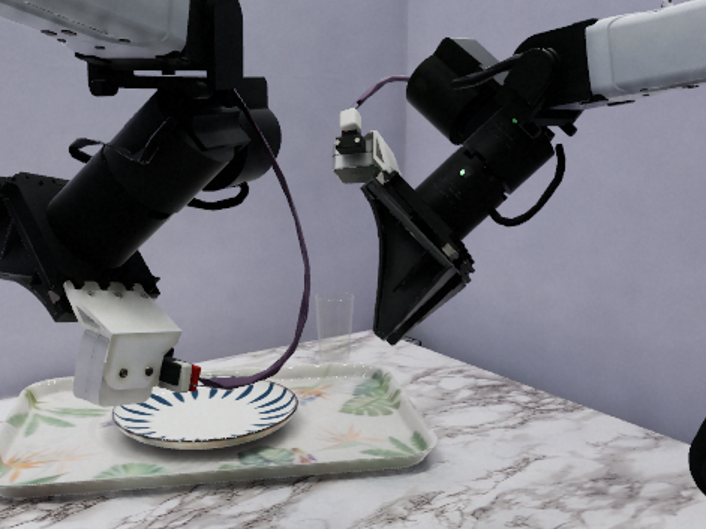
The difference in camera distance, the surface at (285, 30) minus the surface at (475, 212), is fifty-three centimetres.
Of the surface at (369, 292) and the surface at (397, 313), the lower depth value goes to the surface at (397, 313).
The surface at (294, 188) sits deeper in the scene than the surface at (51, 53), by twenty-three centimetres.
